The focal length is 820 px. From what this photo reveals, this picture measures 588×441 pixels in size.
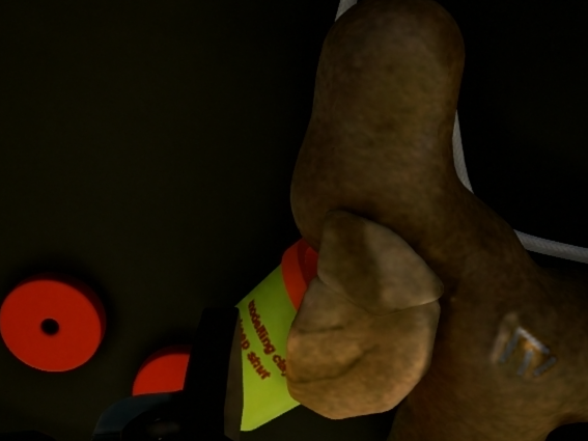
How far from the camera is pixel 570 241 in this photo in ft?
0.943

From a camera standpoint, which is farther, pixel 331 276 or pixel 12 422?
pixel 12 422

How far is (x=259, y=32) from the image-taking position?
26.5 centimetres

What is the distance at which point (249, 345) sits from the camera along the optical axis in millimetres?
259

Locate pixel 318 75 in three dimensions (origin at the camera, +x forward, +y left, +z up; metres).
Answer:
(0.239, -0.007, 0.043)

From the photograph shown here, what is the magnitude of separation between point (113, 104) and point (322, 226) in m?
0.086

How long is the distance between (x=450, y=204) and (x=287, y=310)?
0.059m

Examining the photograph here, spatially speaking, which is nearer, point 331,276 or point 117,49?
point 331,276

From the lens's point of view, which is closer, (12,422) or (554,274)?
(554,274)

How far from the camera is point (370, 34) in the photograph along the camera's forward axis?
217 millimetres

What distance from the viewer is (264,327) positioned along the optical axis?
256 mm

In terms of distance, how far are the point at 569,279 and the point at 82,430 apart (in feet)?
0.612

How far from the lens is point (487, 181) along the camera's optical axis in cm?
28.0

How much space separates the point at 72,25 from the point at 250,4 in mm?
58

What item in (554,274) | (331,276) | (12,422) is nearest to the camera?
(331,276)

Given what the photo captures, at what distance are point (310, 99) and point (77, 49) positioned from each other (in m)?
0.078

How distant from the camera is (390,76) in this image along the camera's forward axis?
0.714 feet

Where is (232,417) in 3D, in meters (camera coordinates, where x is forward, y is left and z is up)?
(0.135, 0.010, -0.032)

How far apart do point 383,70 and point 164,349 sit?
13.8 cm

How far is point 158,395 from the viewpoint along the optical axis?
128 mm

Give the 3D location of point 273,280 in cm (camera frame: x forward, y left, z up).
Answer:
(26.2, 0.7, -1.9)

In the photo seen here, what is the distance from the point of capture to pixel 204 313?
14.9 centimetres

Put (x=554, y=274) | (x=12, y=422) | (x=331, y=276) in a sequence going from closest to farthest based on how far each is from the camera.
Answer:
(x=331, y=276), (x=554, y=274), (x=12, y=422)
